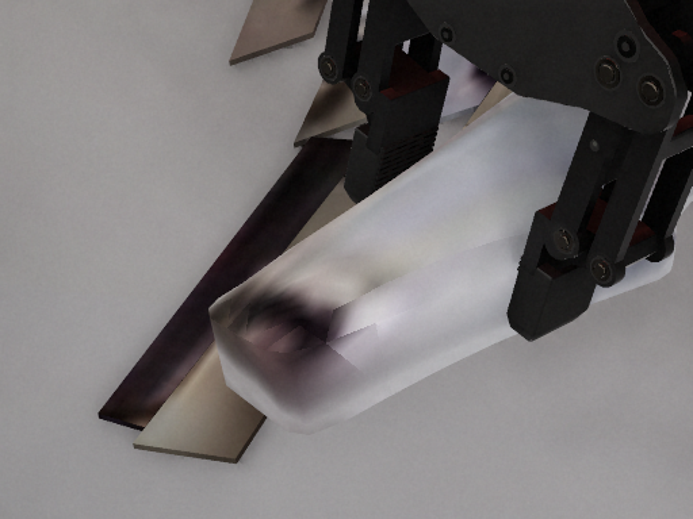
> How far is the spot at pixel (x=91, y=435) from where the picture was taken in metres? Return JSON.
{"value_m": 0.498}
> How far away does the spot at pixel (x=159, y=498) sit from the point where this was shot in metres? Return JSON.
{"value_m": 0.485}
> From this vantage point, how far off is the spot at pixel (x=487, y=185) in metres? Return JSON.
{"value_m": 0.443}
> Check whether the spot at pixel (x=237, y=175) lies at a greater depth than the spot at pixel (x=594, y=162). Return JSON.
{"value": true}
> How far back from the lens is the spot at pixel (x=163, y=143) in metres? Return JSON.
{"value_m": 0.558}
